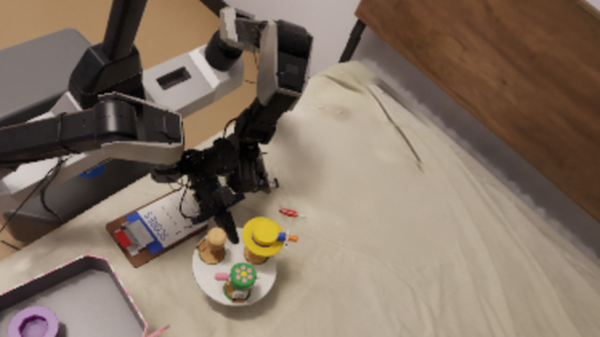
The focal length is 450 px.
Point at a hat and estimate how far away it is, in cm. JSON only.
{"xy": [26, 331], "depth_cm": 77.0}
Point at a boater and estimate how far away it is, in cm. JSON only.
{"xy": [260, 231], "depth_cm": 88.4}
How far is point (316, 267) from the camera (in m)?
1.097
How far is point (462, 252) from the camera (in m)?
1.243
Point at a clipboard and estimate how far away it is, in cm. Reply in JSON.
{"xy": [127, 239], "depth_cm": 96.6}
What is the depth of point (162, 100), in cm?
108.3
